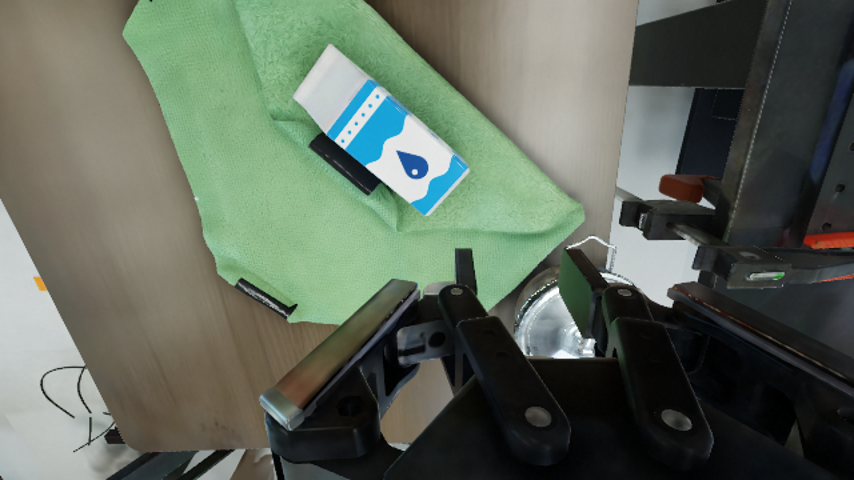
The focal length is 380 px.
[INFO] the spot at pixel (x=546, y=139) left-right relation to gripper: Right
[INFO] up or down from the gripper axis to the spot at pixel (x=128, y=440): Down
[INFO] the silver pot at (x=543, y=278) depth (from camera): 28 cm
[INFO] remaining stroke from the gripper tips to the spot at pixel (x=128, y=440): 10 cm
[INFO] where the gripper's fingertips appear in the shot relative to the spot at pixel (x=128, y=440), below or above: Above
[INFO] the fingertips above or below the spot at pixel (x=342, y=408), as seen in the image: Above
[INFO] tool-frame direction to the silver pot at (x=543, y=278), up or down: Down
